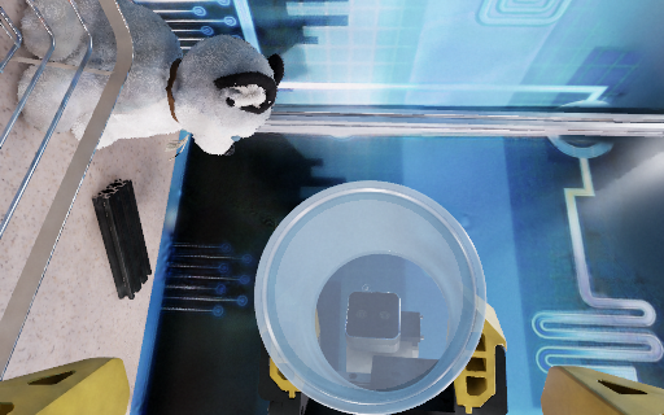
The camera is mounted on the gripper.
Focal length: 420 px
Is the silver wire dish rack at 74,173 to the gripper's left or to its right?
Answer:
Left
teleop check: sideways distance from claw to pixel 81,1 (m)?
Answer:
0.235 metres left
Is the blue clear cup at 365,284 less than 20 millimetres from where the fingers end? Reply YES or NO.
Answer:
NO
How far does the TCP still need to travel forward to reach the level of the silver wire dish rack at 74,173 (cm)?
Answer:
21.0 centimetres
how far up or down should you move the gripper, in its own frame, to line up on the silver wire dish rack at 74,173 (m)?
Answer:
0.021 metres down
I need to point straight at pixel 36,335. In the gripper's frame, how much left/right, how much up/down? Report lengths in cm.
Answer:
28.9 centimetres left, 20.3 centimetres down
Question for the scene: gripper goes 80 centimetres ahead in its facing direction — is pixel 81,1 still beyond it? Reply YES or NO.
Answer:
NO
